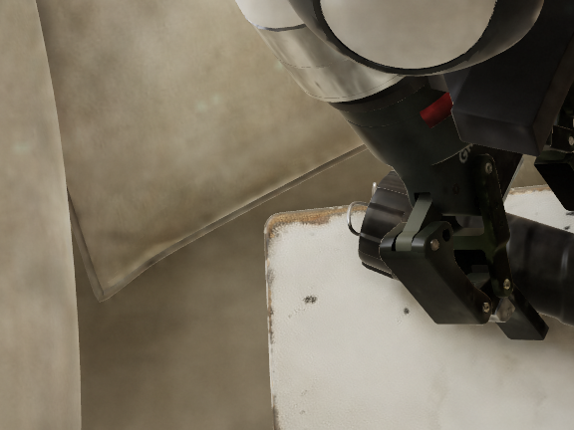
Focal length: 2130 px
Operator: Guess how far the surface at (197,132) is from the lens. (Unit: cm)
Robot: Approx. 126.1 cm
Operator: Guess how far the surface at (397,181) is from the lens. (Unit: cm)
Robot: Approx. 105.7 cm
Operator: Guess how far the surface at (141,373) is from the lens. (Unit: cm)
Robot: Approx. 139.5 cm
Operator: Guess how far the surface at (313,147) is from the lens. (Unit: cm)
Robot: Approx. 128.5 cm
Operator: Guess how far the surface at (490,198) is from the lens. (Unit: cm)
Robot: Approx. 96.6 cm
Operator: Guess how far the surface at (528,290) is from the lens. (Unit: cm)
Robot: Approx. 103.2 cm
